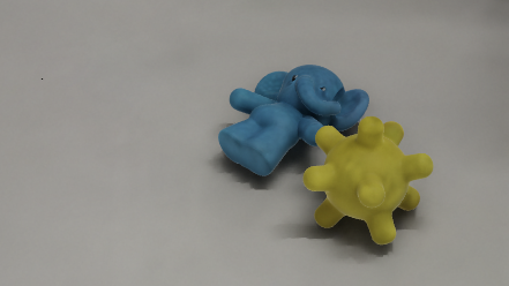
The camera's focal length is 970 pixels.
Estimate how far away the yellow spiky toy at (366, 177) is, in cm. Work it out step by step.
Actual size ≈ 5.6 cm
Edges: (354, 217), (383, 123)
Apparent size = √((383 − 354)² + (217 − 123)²) = 98 px
Depth = focal length × actual size / apparent size = 970 × 5.6 / 98 = 55.4 cm
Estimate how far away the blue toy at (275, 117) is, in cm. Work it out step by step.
Actual size ≈ 8.9 cm
Edges: (221, 149), (341, 80)
Apparent size = √((341 − 221)² + (149 − 80)²) = 138 px
Depth = focal length × actual size / apparent size = 970 × 8.9 / 138 = 62.6 cm
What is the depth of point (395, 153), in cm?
54.3
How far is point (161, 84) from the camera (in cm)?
68.9
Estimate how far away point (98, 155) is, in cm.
64.5
